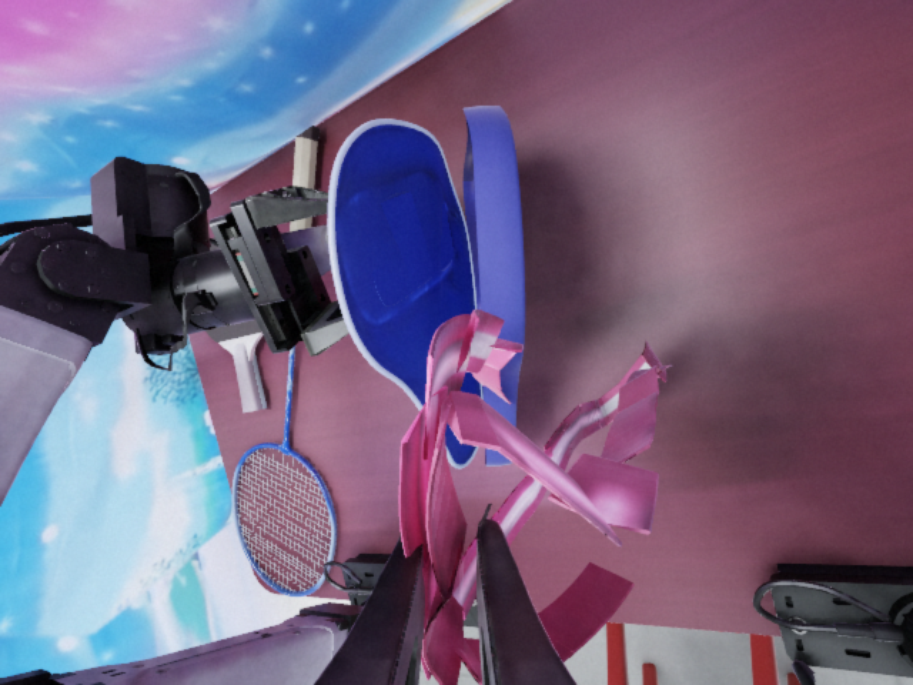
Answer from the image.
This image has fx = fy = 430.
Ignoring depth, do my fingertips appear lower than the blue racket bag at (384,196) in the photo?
yes
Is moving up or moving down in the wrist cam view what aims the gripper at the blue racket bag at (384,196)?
up
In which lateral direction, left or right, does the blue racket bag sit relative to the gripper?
left
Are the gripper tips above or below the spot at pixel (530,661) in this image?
above
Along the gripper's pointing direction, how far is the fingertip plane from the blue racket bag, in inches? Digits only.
9.2
